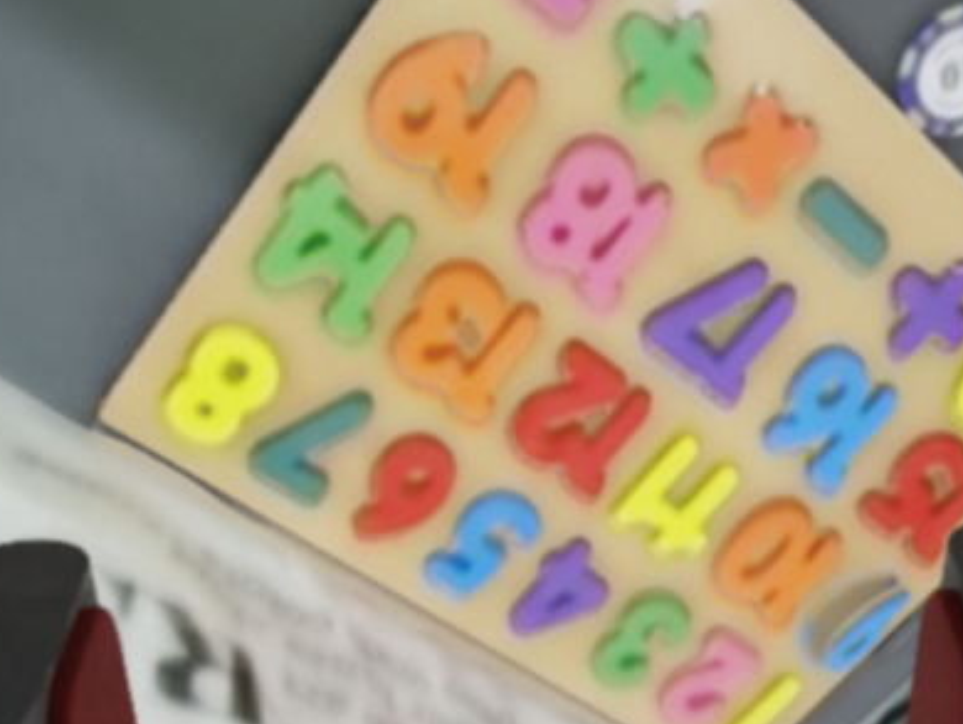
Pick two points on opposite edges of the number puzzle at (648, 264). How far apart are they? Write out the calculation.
Real size ≈ 23.0 cm
Opposite edges: (343, 563), (854, 63)
Size in pixels = √((854 - 343)² + (563 - 63)²) = 715 px
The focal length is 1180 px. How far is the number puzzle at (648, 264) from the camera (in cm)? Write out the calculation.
Distance = focal length · real size / size in pixels = 1180 · 23.0 / 715 = 38.0 cm
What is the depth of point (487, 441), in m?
0.398
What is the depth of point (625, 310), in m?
0.383
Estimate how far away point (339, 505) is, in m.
0.402
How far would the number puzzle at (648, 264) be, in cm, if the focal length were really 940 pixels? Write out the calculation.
Distance = focal length · real size / size in pixels = 940 · 23.0 / 715 = 30.2 cm
